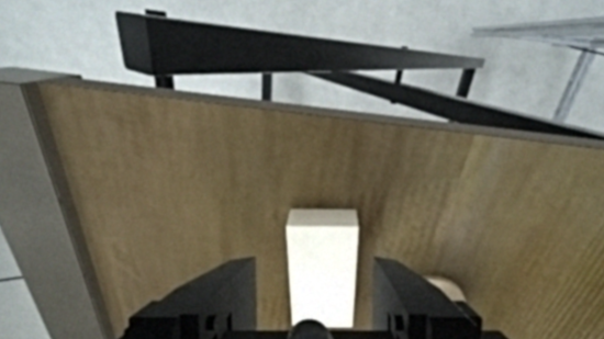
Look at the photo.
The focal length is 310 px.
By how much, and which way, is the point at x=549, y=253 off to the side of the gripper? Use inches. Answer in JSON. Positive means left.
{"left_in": -4.4}
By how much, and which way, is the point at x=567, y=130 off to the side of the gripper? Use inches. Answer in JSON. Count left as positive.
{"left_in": -7.2}
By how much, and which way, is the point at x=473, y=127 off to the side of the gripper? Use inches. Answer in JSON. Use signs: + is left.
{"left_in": -2.6}
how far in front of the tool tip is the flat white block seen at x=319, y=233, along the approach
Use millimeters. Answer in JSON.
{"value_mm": 11}
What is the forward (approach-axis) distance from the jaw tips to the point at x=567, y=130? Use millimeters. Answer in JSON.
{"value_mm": 118}
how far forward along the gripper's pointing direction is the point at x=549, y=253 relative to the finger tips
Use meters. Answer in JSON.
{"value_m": 0.032}
